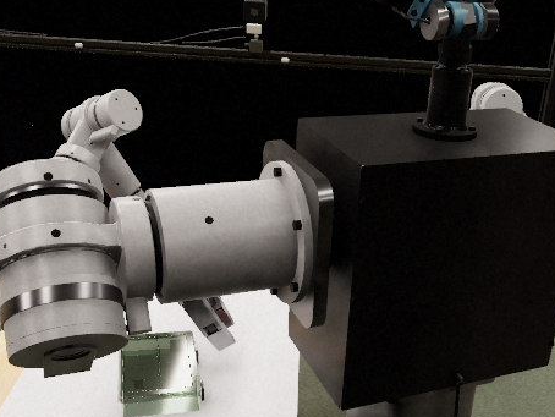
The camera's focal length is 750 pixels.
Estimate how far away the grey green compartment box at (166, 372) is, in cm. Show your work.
Actual size ≈ 13.4 cm
Edge pixels: (118, 377), (197, 369)
Size in pixels = √((197 - 118)² + (377 - 369)²) = 79 px
Depth = focal length · actual size / size in pixels = 750 · 13.4 / 79 = 127.2 cm
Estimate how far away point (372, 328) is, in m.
0.79
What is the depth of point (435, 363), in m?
0.85
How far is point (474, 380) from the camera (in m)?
0.89
